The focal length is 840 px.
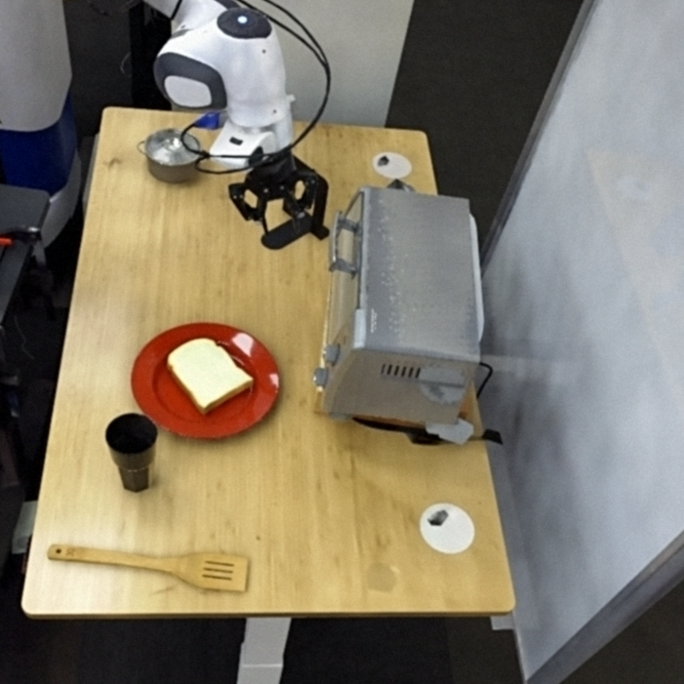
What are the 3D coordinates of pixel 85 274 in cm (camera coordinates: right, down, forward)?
(-49.0, -12.6, 161.8)

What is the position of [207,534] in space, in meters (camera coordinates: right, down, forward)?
(-0.212, 0.303, 1.297)

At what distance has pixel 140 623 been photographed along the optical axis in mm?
1975

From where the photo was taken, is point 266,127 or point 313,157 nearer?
point 266,127

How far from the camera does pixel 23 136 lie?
222.9 cm

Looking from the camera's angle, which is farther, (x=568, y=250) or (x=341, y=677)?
(x=341, y=677)

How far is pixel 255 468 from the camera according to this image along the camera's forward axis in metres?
1.39

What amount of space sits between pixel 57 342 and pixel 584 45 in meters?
1.64

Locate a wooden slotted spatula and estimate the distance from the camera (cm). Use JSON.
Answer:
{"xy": [192, 573], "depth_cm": 124.2}

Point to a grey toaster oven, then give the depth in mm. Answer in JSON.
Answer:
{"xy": [416, 304], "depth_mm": 1339}

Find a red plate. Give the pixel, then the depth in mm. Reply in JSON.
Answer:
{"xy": [175, 417], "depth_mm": 1417}

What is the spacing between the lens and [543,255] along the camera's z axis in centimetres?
181.2

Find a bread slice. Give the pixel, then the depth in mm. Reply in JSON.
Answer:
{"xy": [213, 379], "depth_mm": 1466}

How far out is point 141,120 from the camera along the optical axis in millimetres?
1944

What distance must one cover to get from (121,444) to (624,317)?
2.833 feet

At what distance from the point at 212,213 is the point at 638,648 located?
60.45 inches

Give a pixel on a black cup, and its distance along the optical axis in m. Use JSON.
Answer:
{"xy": [132, 435], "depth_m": 1.303}

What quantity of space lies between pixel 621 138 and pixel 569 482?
2.075ft

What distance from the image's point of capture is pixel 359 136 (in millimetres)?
2018

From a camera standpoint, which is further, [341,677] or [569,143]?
[341,677]

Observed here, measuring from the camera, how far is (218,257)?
1.70m

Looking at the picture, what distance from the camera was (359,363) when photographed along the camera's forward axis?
1.30m
